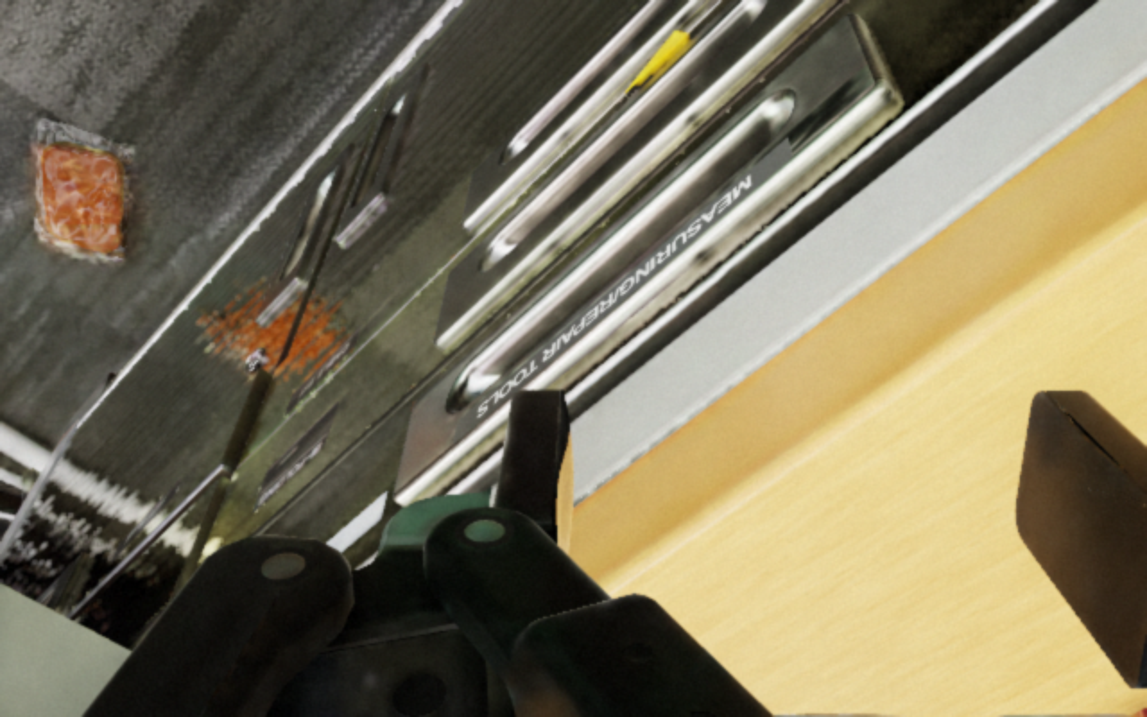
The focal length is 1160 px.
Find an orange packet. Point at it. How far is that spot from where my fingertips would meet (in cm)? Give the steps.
Where the fingertips would meet: at (789, 437), depth ≈ 16.5 cm
Orange packet: at (65, 190), depth ≈ 129.4 cm
Forward = object depth - fingertip depth = 129.4 - 16.5 = 112.9 cm
Right of the fingertips ≈ -59.6 cm
Down from the fingertips ≈ -19.7 cm
Straight-line distance = sqrt(forward^2 + right^2 + down^2) = sqrt(112.9^2 + (-59.6)^2 + (-19.7)^2) = 129.2 cm
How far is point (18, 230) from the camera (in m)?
1.349
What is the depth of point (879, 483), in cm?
24.7
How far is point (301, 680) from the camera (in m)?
0.106
